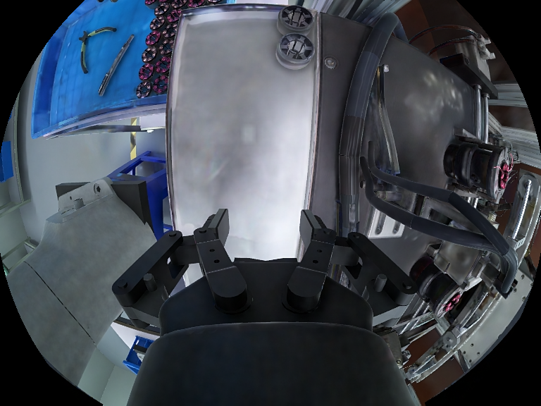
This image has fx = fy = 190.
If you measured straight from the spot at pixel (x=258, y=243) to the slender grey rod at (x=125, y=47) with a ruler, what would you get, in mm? Roughly 444 mm
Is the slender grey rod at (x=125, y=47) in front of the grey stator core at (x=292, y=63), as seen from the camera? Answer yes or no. No
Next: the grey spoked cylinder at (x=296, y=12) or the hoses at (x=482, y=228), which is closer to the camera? The hoses
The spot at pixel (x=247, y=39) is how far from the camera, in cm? Roughly 14.4 cm
